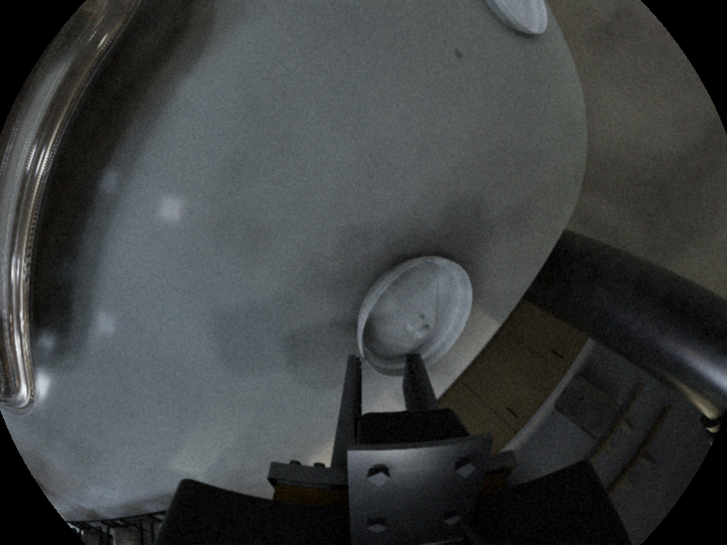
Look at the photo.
The white cup lid located at (x=432, y=311) appears at a camera distance of 20.1 centimetres.
From the viewpoint of this photo, the surface at (x=244, y=39) is 8.6 centimetres away.
The real-world distance between the surface at (x=170, y=348) and the surface at (x=405, y=5) is approximately 25.4 centimetres.
The surface at (x=368, y=285) has a depth from the camera of 16.9 centimetres.
The photo places the surface at (x=337, y=299) at a depth of 16.3 centimetres.
The surface at (x=170, y=348) sits 12.5 centimetres from the camera.
The surface at (x=611, y=346) lies at roughly 27.1 centimetres from the camera.
The distance from the camera to the surface at (x=405, y=5) comes out to 10.5 centimetres.
